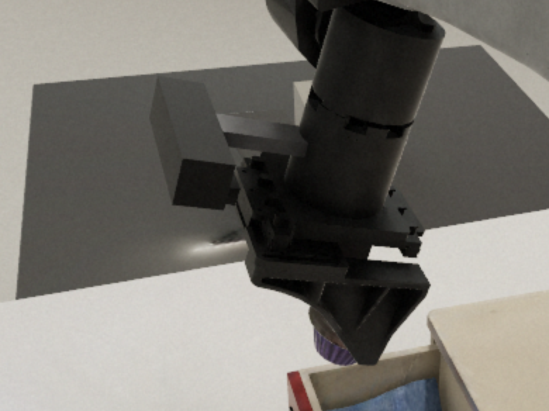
* **depth of pixel (106, 372) (centimetres):** 80.6
* **pixel (316, 37) observed depth (centimetres):** 50.2
* **3D distance between pixel (475, 26) and pixel (489, 341) (centimetres):** 37.2
* **pixel (363, 172) depth (centimetres):** 47.7
* **lens-to-pixel (489, 341) distance (centimetres):** 65.3
* **range pixel (511, 393) to pixel (316, 37) (centimetres):** 27.7
* **pixel (475, 26) distance from viewpoint (centimetres):** 32.9
* **farthest of pixel (531, 251) and pixel (511, 393):** pixel (531, 251)
